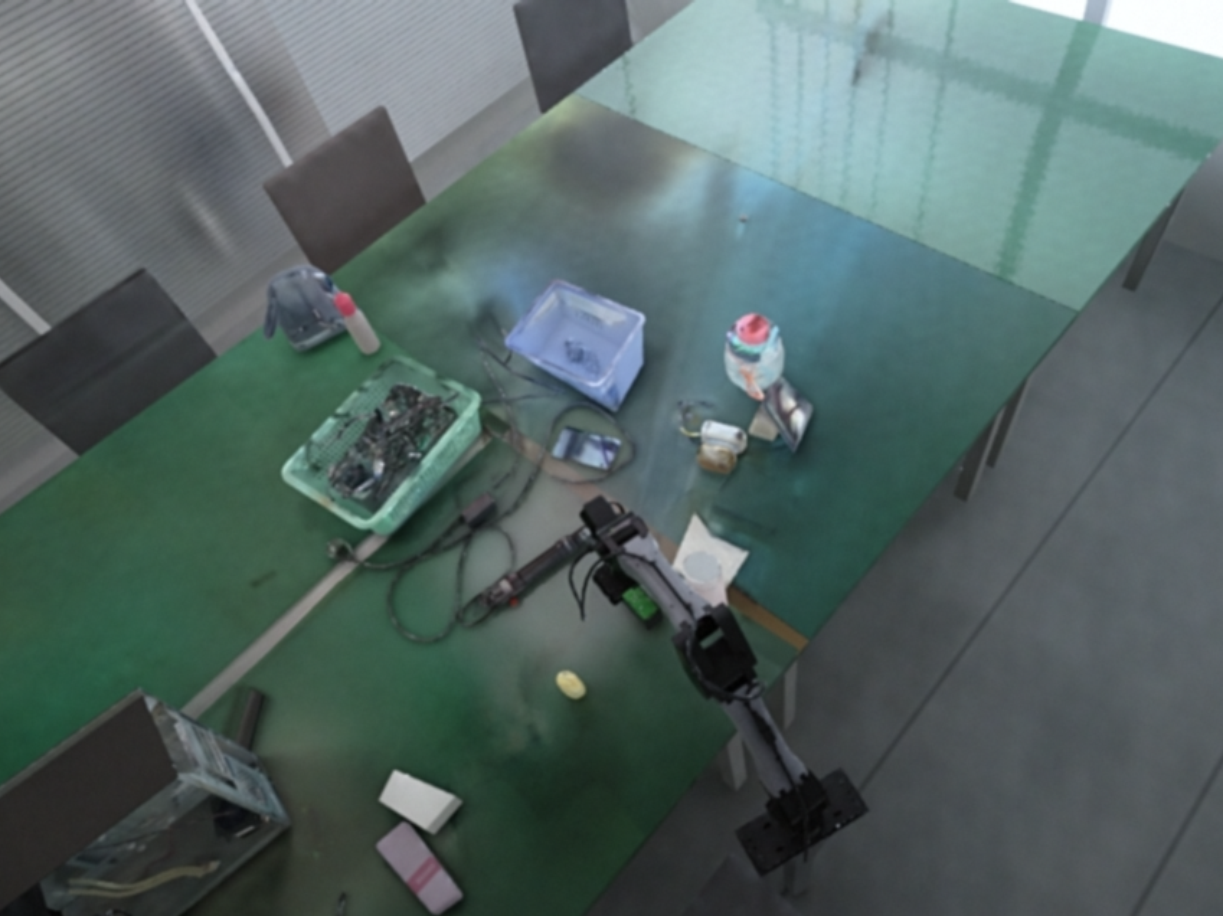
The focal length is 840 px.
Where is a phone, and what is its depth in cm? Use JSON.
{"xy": [591, 457], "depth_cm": 183.9}
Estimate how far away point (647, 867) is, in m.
2.075
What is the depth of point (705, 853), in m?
2.074
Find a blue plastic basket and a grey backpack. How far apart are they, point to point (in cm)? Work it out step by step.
Blue plastic basket: pixel (569, 334), depth ≈ 206.0 cm
Grey backpack: pixel (306, 290), depth ≈ 204.3 cm
Offset in the image plane ≈ 64.9 cm
Depth offset = 206.0 - 204.3 = 1.7 cm
Straight-line distance = √(offset in the image plane² + depth offset²) = √(64.9² + 1.7²) = 64.9 cm
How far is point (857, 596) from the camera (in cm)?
238.0
